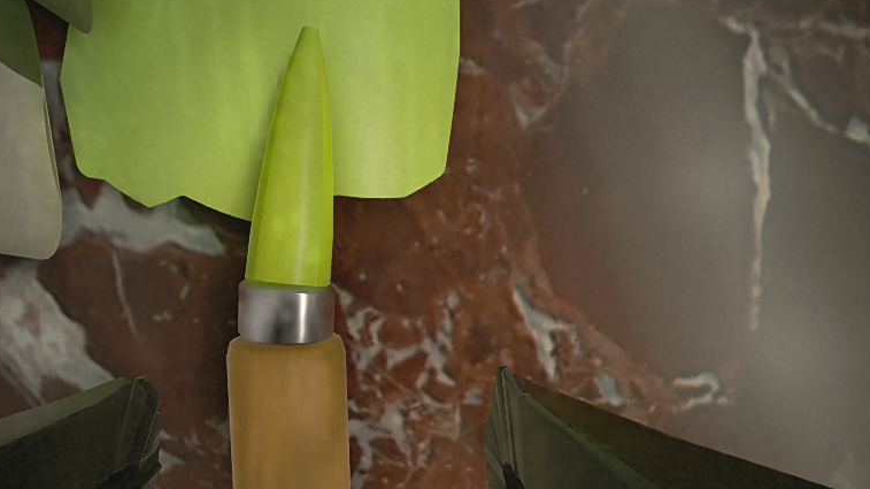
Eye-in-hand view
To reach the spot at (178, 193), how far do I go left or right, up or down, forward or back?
Left by 1.1 inches / up by 1.0 inches / forward by 1.4 inches.
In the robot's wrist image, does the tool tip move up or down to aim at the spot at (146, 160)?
Up.
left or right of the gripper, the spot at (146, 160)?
Left.
